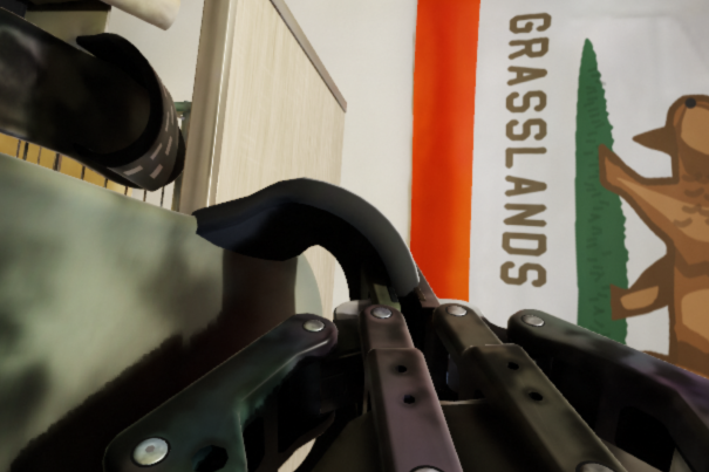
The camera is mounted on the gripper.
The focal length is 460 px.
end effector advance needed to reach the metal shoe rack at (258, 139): 158 millimetres
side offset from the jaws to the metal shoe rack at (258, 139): Left 60 millimetres
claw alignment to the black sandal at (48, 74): Left 237 millimetres, up 74 millimetres
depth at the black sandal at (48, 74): 379 millimetres
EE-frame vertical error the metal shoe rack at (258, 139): Up 31 millimetres
